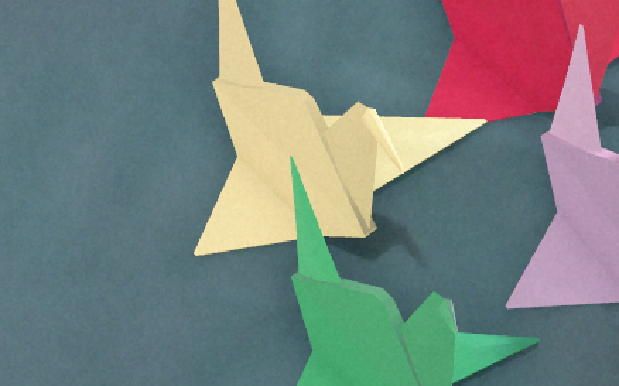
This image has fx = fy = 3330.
In camera coordinates, the lilac crane at (614, 255) has a depth of 562 mm.
As far as I can tell, the green crane at (389, 355) is 536 mm from the camera.
The actual distance between the cream crane at (252, 187) and the red crane at (478, 77) is close to 46 mm.
Relative to the camera, the cream crane at (252, 187) sits at a depth of 574 mm.
The z-distance from the camera to point (246, 197) is 573 mm.
The range from the camera to the red crane at (478, 77) is 586 mm.
From the viewpoint of this photo, point (345, 140) is 542 mm away.
